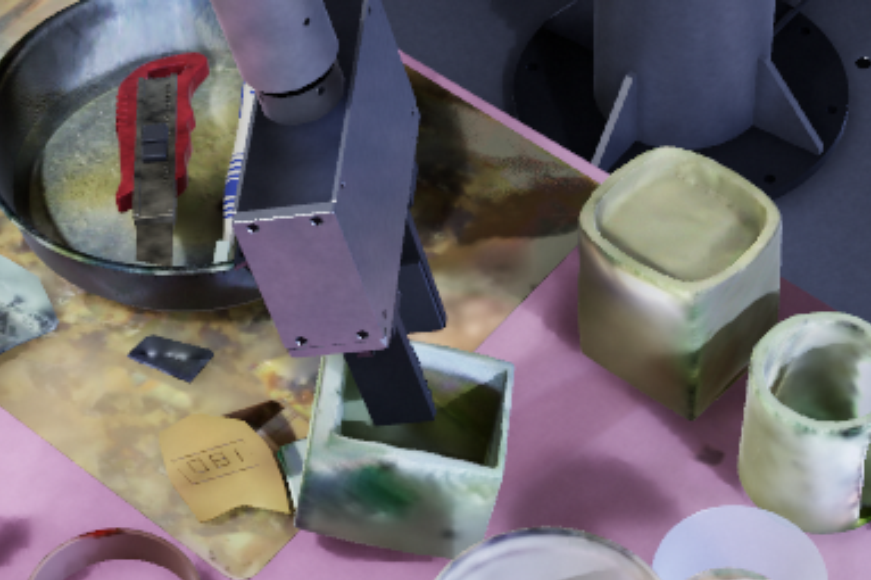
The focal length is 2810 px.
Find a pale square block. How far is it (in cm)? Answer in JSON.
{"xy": [674, 315], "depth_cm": 130.8}
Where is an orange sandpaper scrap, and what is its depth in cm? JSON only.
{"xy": [230, 474], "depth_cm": 133.8}
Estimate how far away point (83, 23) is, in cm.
148.3
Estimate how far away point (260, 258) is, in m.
1.142
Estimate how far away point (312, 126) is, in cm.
115.2
